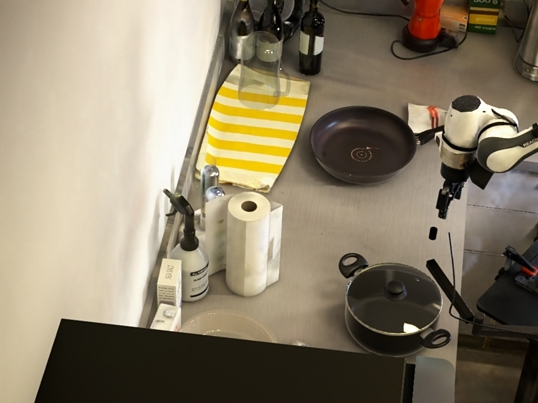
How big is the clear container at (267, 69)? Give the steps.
True size ≈ 24.0 cm
Edges: (264, 31), (264, 110)
Size in pixels = 110 - 31 = 79 px
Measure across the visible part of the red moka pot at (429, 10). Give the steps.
True size ≈ 8.9 cm
Edges: (411, 17), (439, 20)
Size in pixels = sqrt((439 - 411)^2 + (20 - 17)^2) = 28 px
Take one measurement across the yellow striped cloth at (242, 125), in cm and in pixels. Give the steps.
True size ≈ 26.6 cm
Edges: (209, 116), (295, 141)
Size in pixels = sqrt((295 - 209)^2 + (141 - 116)^2) = 90 px
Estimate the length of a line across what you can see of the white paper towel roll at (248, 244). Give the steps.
True size ≈ 19.7 cm
Edges: (205, 244), (280, 244)
Size in pixels = 280 - 205 = 75 px
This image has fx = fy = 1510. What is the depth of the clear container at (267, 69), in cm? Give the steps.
Distance from the camera = focal length * true size / size in pixels = 1510 * 24.0 / 79 = 458.7 cm
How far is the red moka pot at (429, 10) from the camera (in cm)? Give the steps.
Distance from the camera = focal length * true size / size in pixels = 1510 * 8.9 / 28 = 480.0 cm
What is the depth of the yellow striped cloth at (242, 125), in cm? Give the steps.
Distance from the camera = focal length * true size / size in pixels = 1510 * 26.6 / 90 = 446.3 cm
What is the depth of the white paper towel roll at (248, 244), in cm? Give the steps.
Distance from the camera = focal length * true size / size in pixels = 1510 * 19.7 / 75 = 396.6 cm
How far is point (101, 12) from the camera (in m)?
2.817
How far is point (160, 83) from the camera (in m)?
3.634
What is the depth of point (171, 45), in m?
3.725
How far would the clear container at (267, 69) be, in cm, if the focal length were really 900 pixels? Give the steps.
Distance from the camera = focal length * true size / size in pixels = 900 * 24.0 / 79 = 273.4 cm
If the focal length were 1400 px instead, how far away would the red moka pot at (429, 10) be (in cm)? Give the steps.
Distance from the camera = focal length * true size / size in pixels = 1400 * 8.9 / 28 = 445.0 cm
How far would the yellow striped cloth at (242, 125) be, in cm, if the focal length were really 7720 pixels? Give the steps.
Distance from the camera = focal length * true size / size in pixels = 7720 * 26.6 / 90 = 2281.7 cm
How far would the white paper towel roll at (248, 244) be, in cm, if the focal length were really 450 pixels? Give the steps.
Distance from the camera = focal length * true size / size in pixels = 450 * 19.7 / 75 = 118.2 cm
